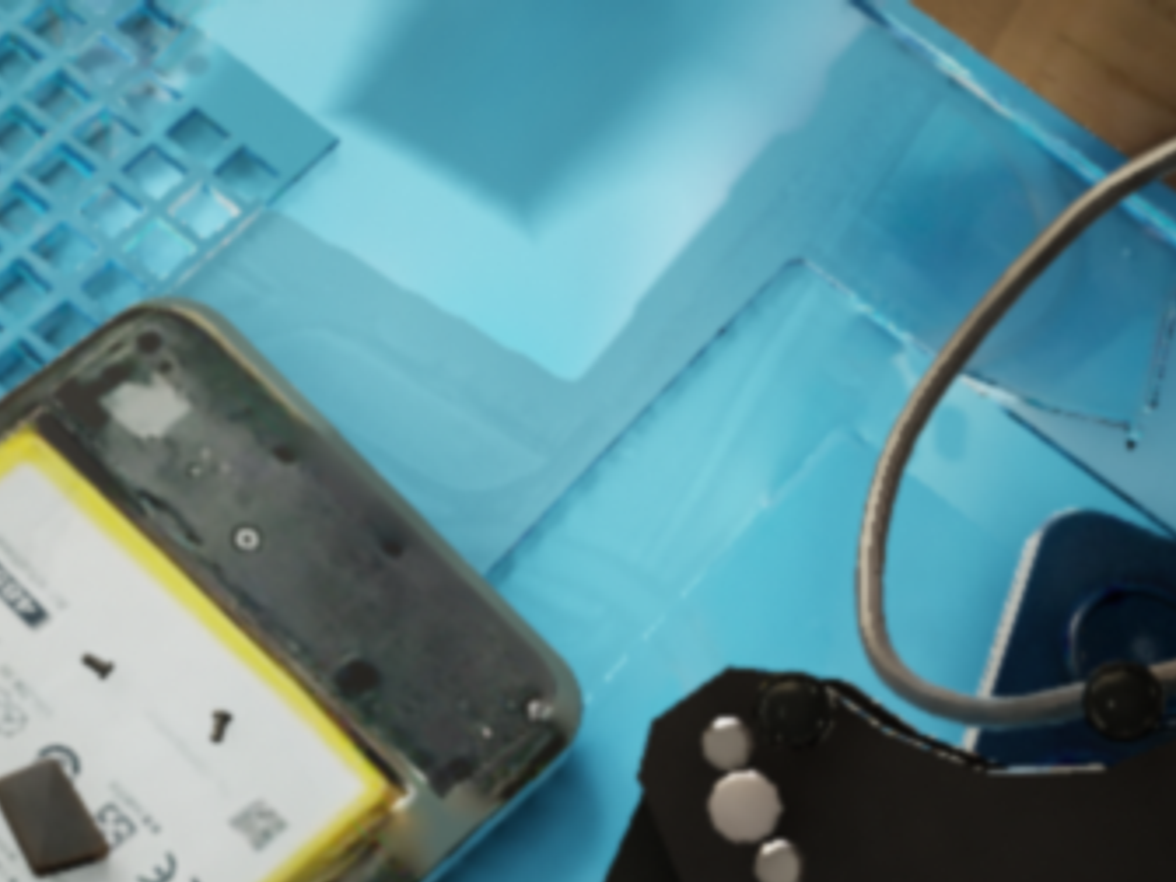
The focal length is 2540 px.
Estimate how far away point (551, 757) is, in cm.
29.2
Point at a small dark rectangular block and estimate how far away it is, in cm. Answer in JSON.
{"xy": [71, 841], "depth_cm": 27.3}
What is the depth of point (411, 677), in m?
0.294
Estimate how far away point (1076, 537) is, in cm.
31.9
